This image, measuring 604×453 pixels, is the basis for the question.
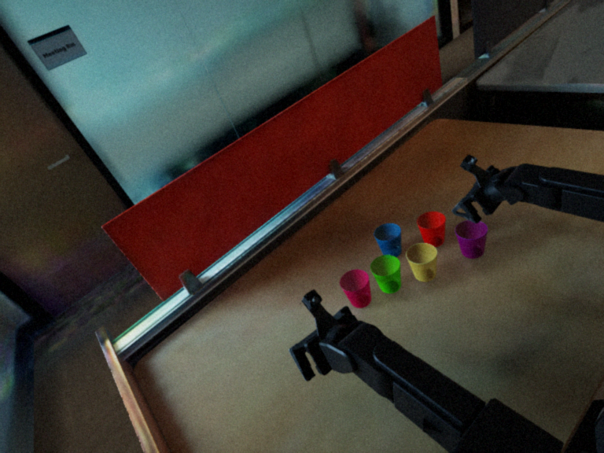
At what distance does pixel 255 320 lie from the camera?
3.477 ft

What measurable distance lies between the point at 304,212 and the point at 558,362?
34.33 inches

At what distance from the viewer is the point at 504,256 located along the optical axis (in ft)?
3.10

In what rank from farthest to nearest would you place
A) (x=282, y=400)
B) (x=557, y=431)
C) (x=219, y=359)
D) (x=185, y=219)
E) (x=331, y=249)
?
1. (x=331, y=249)
2. (x=185, y=219)
3. (x=219, y=359)
4. (x=282, y=400)
5. (x=557, y=431)

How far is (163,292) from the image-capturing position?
3.721 feet

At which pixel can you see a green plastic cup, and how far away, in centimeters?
(388, 280), 92.6 centimeters

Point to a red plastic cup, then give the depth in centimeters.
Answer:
(436,225), 106.4 centimeters

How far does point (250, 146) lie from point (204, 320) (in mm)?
571

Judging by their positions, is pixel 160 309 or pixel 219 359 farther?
pixel 160 309

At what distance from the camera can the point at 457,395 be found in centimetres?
45.1

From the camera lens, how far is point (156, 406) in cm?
93.9

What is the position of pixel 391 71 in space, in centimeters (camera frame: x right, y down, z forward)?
(36.5, -63.2, 148.2)

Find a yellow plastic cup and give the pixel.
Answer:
(420, 255)

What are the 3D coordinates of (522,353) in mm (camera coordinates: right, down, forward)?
(454, 261, 746)

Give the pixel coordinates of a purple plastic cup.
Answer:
(473, 240)

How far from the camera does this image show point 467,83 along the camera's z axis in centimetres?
178.3

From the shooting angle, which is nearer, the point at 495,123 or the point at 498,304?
the point at 498,304

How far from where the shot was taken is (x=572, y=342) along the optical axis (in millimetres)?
731

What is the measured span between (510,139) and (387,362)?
1.18 m

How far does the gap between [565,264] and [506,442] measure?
643mm

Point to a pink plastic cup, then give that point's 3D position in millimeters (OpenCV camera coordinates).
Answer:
(353, 282), at (141, 154, 990)

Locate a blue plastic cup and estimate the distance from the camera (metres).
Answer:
(392, 233), 1.085 metres

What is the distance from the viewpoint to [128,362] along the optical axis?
1.10 metres
